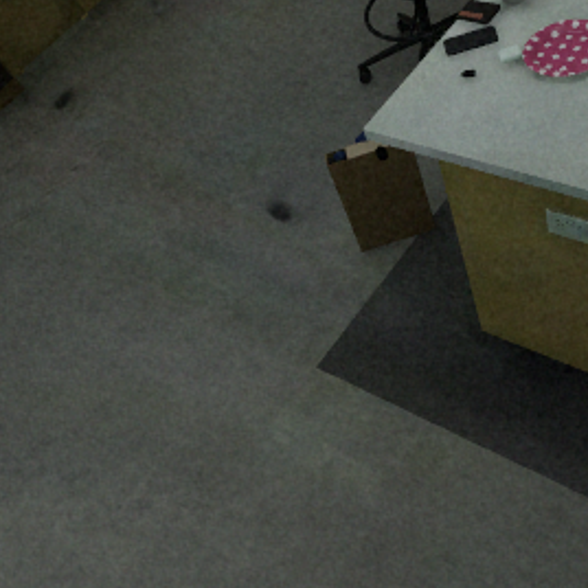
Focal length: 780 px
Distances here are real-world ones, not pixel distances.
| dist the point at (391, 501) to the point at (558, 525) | 0.51 m |
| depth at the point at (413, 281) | 2.90 m |
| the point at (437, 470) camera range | 2.38 m |
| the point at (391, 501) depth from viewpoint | 2.37 m |
